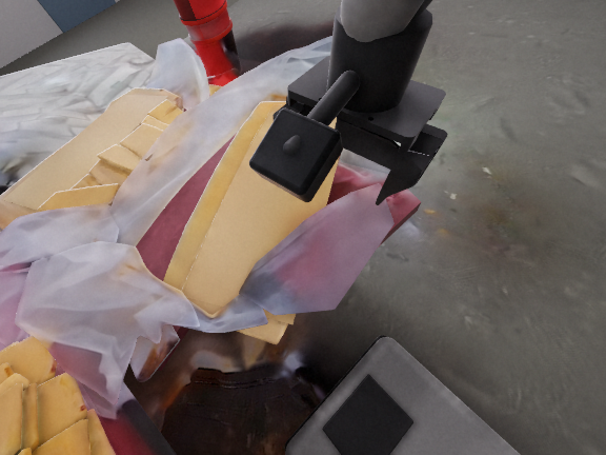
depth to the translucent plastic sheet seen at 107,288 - 54.8 centimetres
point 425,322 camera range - 99.1 centimetres
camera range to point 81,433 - 34.8 centimetres
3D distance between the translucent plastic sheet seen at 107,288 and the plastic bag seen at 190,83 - 89.8 centimetres
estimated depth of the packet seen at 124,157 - 79.4 centimetres
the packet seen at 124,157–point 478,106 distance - 186.4 centimetres
